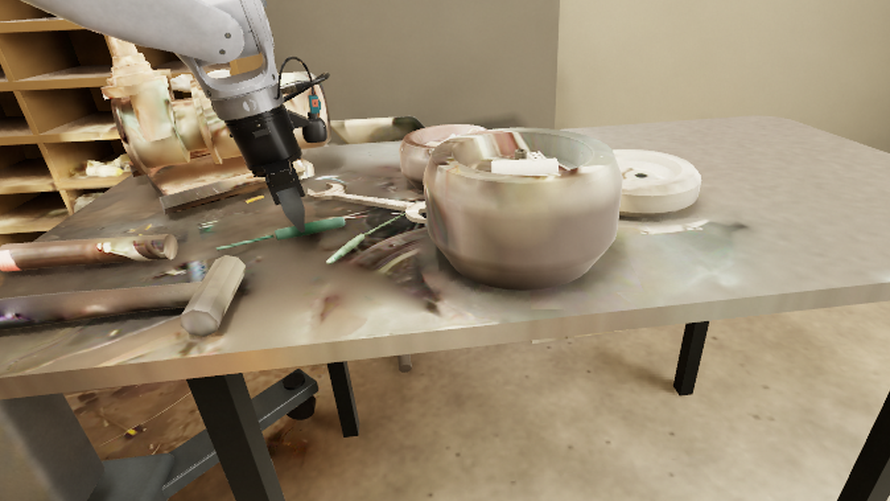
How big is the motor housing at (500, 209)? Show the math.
Physical span ≈ 20.4 cm
Endpoints: (425, 209), (619, 209)
Span in the image = 619 − 425 = 194 px
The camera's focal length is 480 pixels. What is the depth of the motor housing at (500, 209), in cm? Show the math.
Distance = focal length × physical span / span in the image = 480 × 20.4 / 194 = 50.5 cm
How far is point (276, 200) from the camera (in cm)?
58.4
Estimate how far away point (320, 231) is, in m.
0.665
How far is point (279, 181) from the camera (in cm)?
55.0
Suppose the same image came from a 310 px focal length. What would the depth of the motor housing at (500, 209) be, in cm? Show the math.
Distance = focal length × physical span / span in the image = 310 × 20.4 / 194 = 32.6 cm
